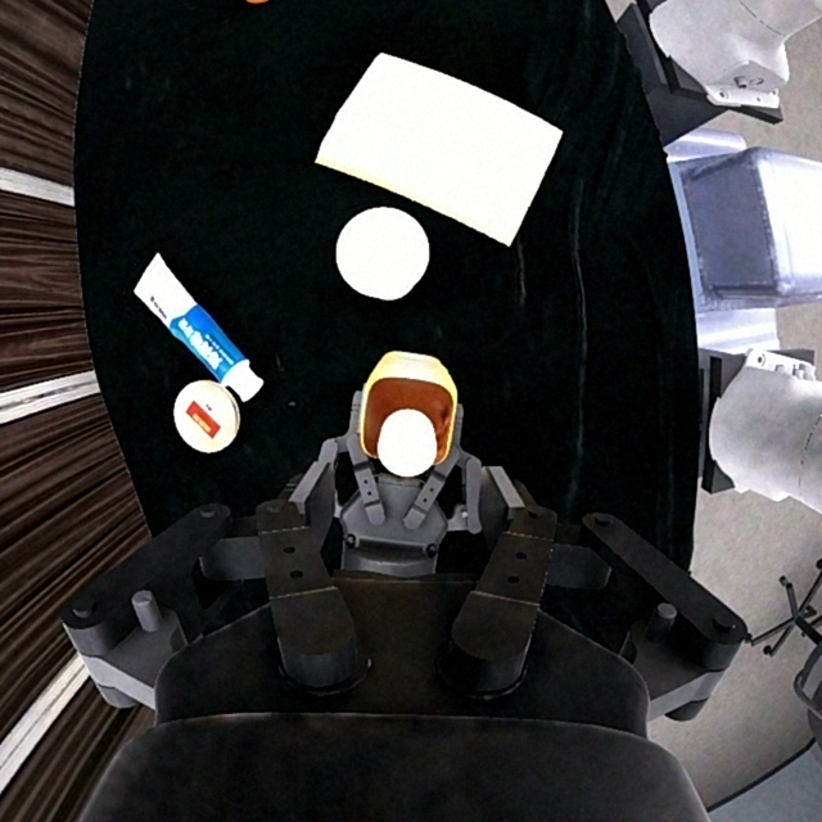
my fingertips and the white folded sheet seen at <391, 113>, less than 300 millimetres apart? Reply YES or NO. NO.
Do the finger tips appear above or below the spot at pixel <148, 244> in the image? Below.
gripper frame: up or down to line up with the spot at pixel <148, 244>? up
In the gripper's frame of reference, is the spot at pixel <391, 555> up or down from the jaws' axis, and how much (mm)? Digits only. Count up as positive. -103
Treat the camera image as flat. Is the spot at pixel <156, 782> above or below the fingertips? Below.
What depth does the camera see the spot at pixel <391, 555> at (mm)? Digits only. 283
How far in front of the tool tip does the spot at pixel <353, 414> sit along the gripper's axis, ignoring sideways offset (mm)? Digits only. 158
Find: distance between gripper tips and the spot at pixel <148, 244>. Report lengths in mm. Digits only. 424
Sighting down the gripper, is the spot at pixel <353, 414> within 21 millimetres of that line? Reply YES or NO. NO.
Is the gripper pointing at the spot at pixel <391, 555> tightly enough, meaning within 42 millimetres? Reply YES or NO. NO.
